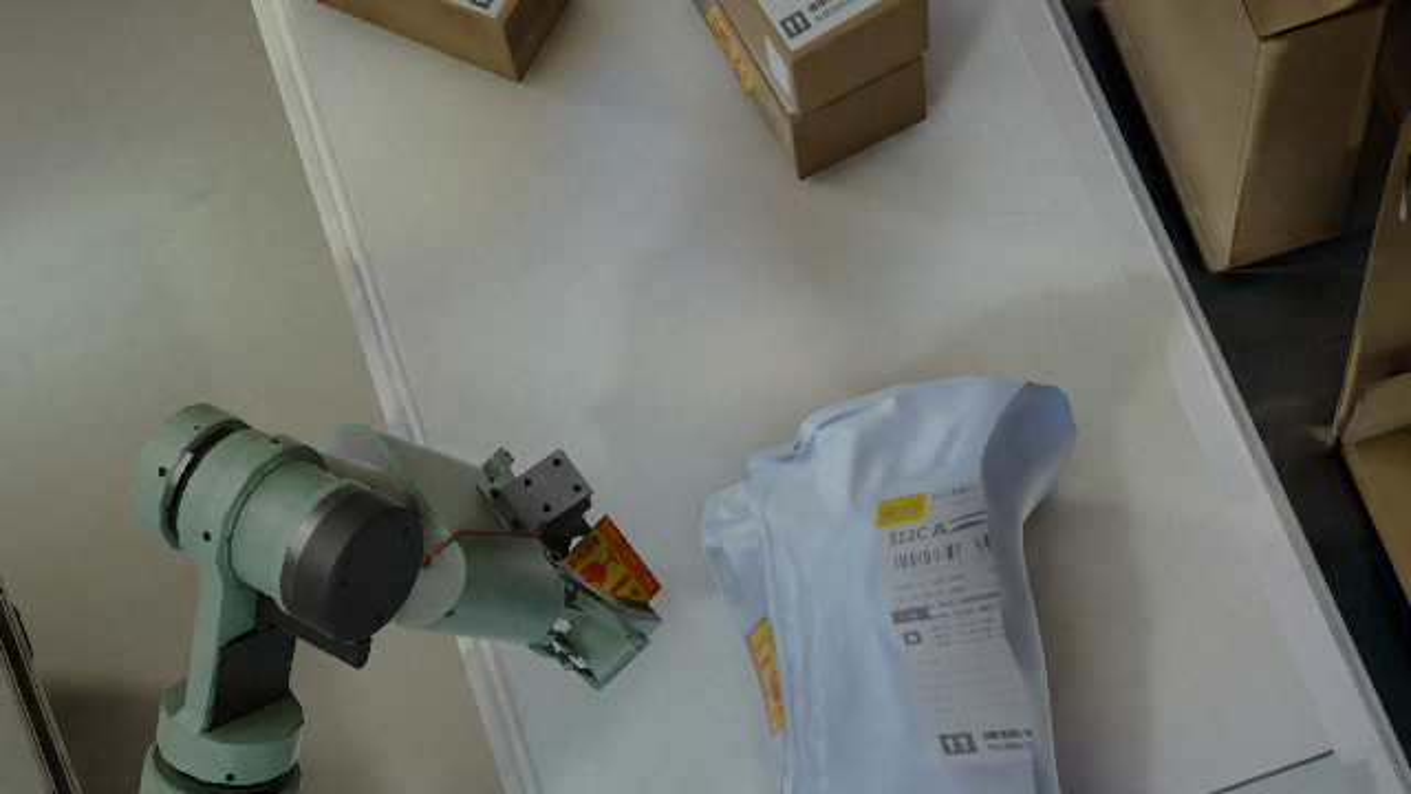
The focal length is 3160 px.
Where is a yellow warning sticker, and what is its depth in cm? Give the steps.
Location: (741, 62)
Opposite edges: (710, 6), (751, 90)
Span in the image = sqrt((751 - 710)^2 + (90 - 6)^2) = 93 px
True span: about 5.0 cm
Distance = focal length * true span / span in the image = 3160 * 5.0 / 93 = 169.9 cm
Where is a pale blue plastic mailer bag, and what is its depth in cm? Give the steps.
Location: (871, 616)
Opposite edges: (717, 584), (1029, 584)
Span in the image = 1029 - 717 = 312 px
True span: about 15.4 cm
Distance = focal length * true span / span in the image = 3160 * 15.4 / 312 = 156.0 cm
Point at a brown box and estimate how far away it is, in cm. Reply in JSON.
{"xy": [887, 117], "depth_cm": 165.5}
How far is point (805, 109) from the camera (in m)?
1.61
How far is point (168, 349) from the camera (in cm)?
249.6
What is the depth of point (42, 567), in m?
2.43
